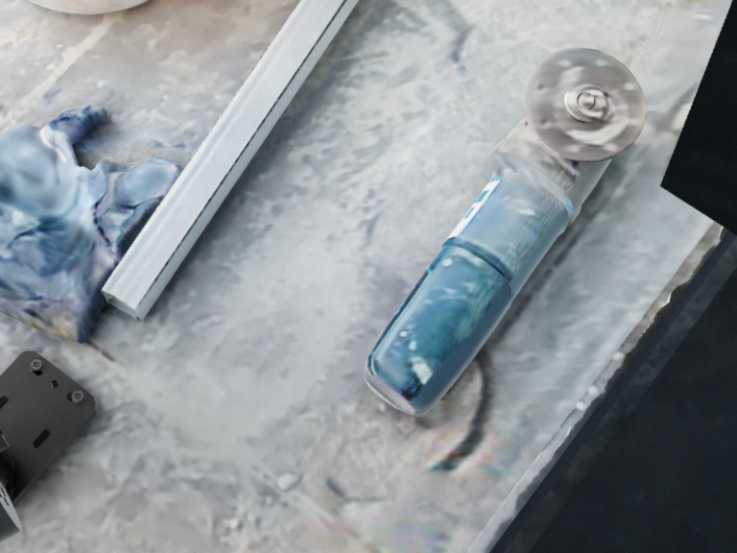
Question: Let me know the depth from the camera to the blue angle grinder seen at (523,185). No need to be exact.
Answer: 40 inches.

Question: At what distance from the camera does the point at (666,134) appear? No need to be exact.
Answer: 43 inches.

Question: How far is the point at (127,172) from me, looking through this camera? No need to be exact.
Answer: 42 inches.

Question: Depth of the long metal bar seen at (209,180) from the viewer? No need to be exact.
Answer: 41 inches.

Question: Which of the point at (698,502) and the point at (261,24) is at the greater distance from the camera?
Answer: The point at (261,24).

